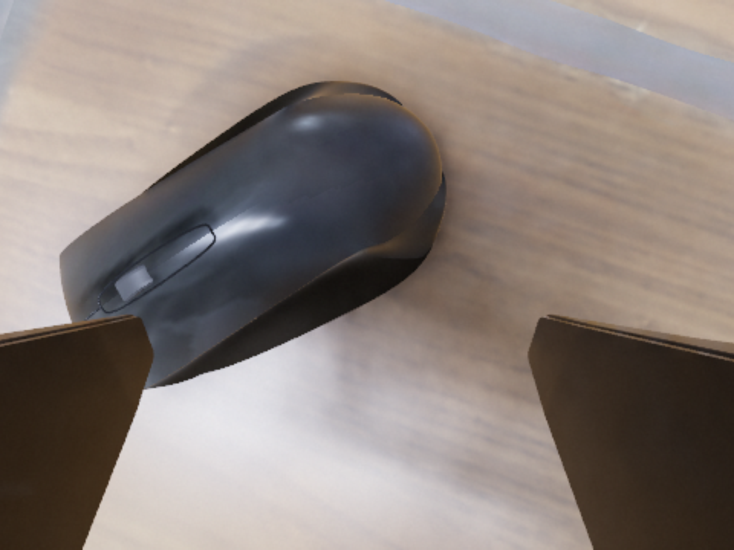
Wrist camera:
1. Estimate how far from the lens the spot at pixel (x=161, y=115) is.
Approximately 180 millimeters.
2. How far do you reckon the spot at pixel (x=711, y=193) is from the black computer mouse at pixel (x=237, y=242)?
Straight line: 145 millimeters.
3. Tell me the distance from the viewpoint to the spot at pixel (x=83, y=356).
About 83 millimeters.
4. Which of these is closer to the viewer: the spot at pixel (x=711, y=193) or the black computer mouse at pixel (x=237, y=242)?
The black computer mouse at pixel (x=237, y=242), it seems.
